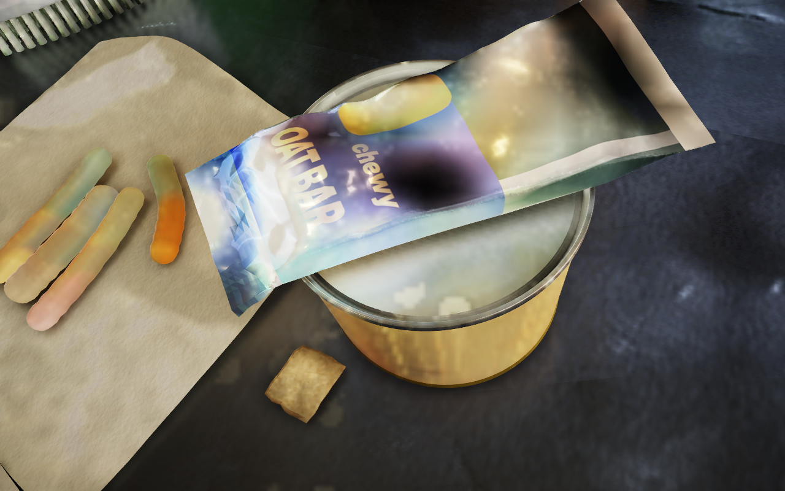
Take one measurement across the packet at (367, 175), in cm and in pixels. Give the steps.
Actual size ≈ 12.1 cm
Edge pixels: (206, 235), (662, 66)
Size in the image = √((662 − 206)² + (235 − 66)²) = 486 px
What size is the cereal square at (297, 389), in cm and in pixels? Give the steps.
Actual size ≈ 2.2 cm
Edge pixels: (284, 410), (322, 353)
Size in the image = √((322 − 284)² + (410 − 353)²) = 69 px
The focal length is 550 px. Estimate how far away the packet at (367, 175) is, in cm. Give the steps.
Depth = focal length × actual size ÷ size in the image = 550 × 12.1 ÷ 486 = 13.7 cm
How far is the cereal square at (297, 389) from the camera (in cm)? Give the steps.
Depth = focal length × actual size ÷ size in the image = 550 × 2.2 ÷ 69 = 17.5 cm
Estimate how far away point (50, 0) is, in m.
0.27
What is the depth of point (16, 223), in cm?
23.3
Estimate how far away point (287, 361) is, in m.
0.19
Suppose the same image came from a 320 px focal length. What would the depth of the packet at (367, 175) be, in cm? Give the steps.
Depth = focal length × actual size ÷ size in the image = 320 × 12.1 ÷ 486 = 8.0 cm
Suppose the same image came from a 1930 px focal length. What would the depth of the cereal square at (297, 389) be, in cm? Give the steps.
Depth = focal length × actual size ÷ size in the image = 1930 × 2.2 ÷ 69 = 61.5 cm
